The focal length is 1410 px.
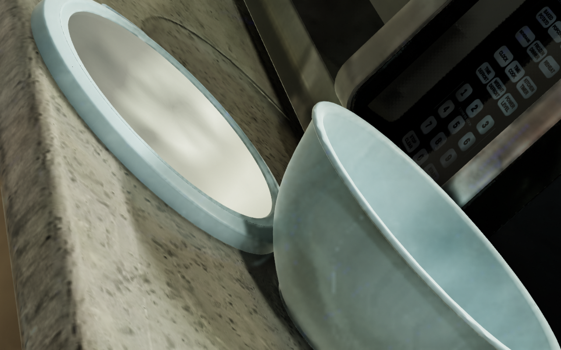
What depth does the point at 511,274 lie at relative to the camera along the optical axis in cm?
78.7

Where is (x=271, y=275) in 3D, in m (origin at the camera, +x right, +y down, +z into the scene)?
(-0.004, 0.053, 0.738)

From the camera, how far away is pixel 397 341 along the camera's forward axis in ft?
2.143

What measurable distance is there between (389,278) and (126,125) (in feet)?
0.502

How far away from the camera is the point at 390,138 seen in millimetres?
885

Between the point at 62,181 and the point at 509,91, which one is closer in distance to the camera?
the point at 62,181

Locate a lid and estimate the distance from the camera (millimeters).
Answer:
(213, 164), 762 millimeters

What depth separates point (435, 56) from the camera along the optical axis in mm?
898

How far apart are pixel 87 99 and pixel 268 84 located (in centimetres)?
37.1

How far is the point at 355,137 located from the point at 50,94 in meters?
0.179

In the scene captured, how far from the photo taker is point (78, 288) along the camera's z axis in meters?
0.551

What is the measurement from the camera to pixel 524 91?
2.680 feet

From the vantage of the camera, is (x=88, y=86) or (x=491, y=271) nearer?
(x=88, y=86)

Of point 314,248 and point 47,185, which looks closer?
point 47,185

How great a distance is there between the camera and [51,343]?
0.533 meters

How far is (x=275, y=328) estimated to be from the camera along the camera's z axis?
684 mm

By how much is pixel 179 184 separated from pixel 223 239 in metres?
0.041

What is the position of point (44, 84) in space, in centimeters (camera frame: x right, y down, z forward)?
(-11.5, -4.4, 68.3)
